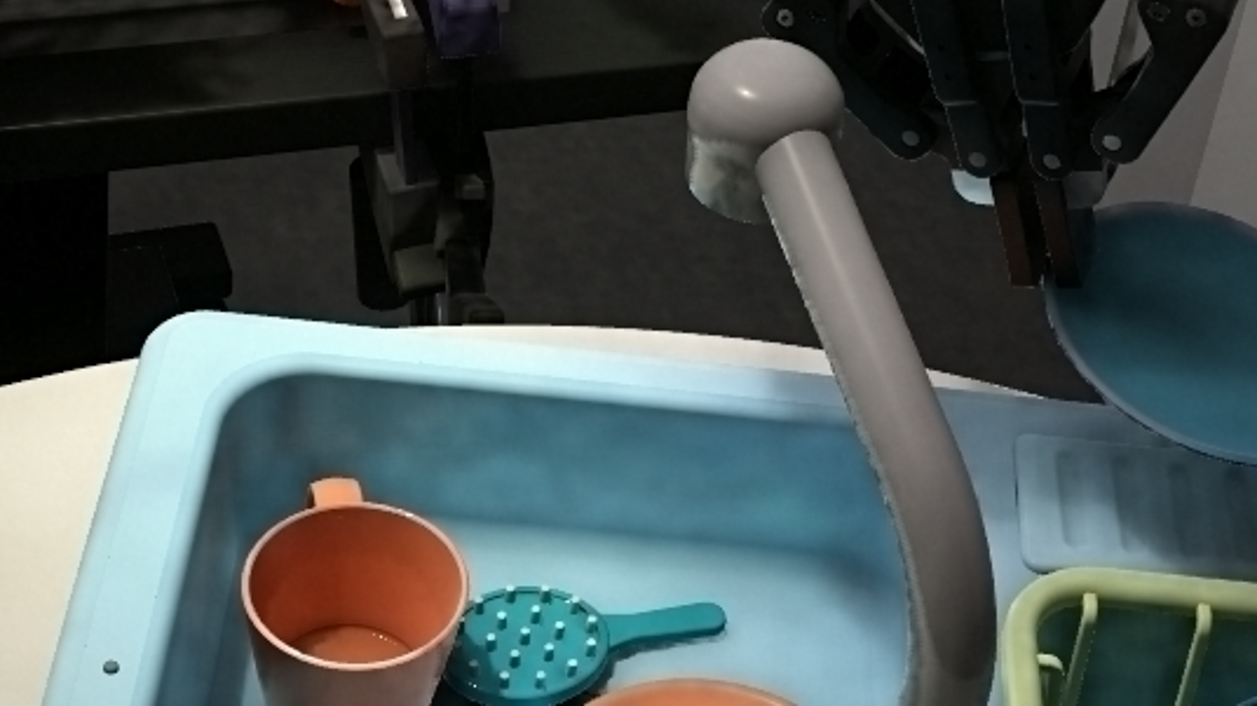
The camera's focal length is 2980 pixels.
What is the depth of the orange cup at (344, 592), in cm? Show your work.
Actual size ≈ 5.8 cm
Edges: (241, 592), (469, 592)
Size in pixels = 469 - 241 = 228 px
Depth = focal length × actual size / size in pixels = 2980 × 5.8 / 228 = 75.8 cm
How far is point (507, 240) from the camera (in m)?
2.67
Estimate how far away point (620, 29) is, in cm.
115.0
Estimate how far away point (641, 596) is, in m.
0.85
